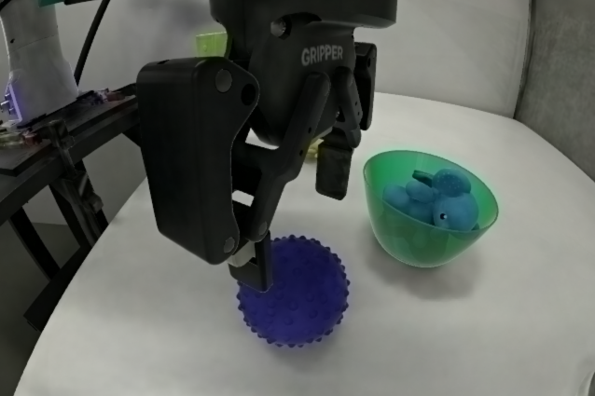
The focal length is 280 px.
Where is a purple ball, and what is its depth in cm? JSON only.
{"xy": [324, 287], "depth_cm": 17.3}
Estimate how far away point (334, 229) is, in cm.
32.8
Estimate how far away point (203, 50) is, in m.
0.375
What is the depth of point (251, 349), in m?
0.212
